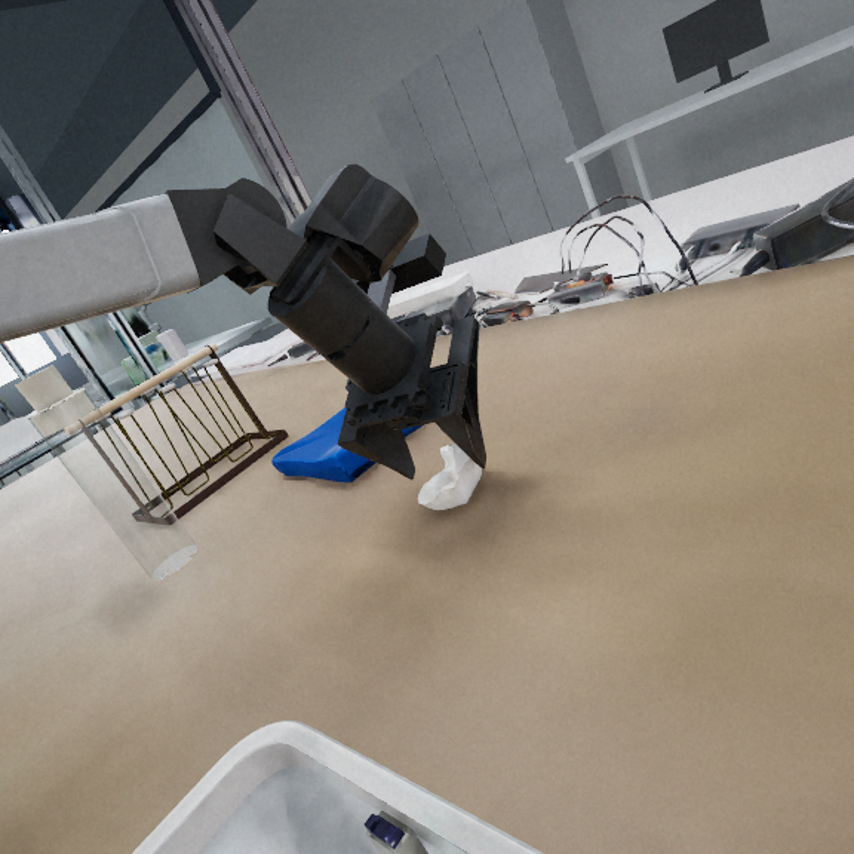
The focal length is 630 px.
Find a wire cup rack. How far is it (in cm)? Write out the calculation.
Location: (275, 435)
Edges: (157, 375), (234, 477)
Apparent size = √((234 - 157)² + (477 - 375)²) = 128 px
Physical size ≈ 18.7 cm
Depth = focal length · physical size / apparent size = 630 · 18.7 / 128 = 92.0 cm
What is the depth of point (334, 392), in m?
1.129
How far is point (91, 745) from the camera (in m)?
0.475
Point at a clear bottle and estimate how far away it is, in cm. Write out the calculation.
Location: (168, 543)
Edges: (57, 406), (181, 570)
Apparent size = √((181 - 57)² + (570 - 406)²) = 206 px
Physical size ≈ 21.4 cm
Depth = focal length · physical size / apparent size = 630 · 21.4 / 206 = 65.4 cm
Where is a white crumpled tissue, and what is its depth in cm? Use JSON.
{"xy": [463, 467], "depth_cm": 53.5}
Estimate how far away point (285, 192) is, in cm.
114.9
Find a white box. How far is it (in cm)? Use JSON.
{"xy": [448, 292], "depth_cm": 125.9}
